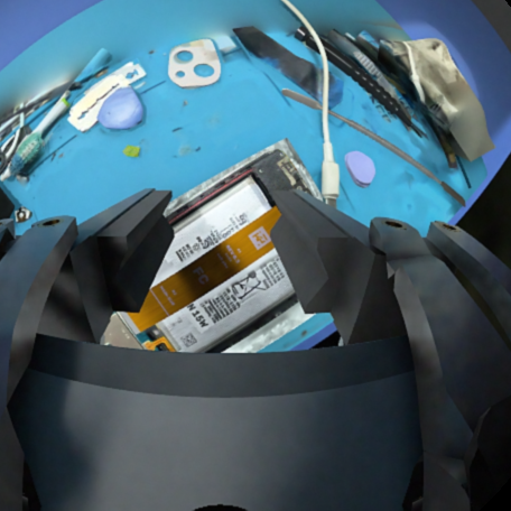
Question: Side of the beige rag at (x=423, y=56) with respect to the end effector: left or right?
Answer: right

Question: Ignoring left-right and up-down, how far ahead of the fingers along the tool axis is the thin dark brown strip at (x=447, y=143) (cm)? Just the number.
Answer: 4.3

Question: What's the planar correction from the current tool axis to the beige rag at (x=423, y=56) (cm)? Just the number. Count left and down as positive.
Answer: -14.2, -11.2

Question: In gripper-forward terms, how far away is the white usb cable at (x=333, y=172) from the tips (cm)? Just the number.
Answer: 2.7

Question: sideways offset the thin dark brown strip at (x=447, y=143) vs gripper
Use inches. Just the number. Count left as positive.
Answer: -6.7

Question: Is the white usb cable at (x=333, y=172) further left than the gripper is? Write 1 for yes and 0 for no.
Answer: 0

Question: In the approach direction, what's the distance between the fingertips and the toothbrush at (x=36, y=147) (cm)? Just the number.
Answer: 2.5

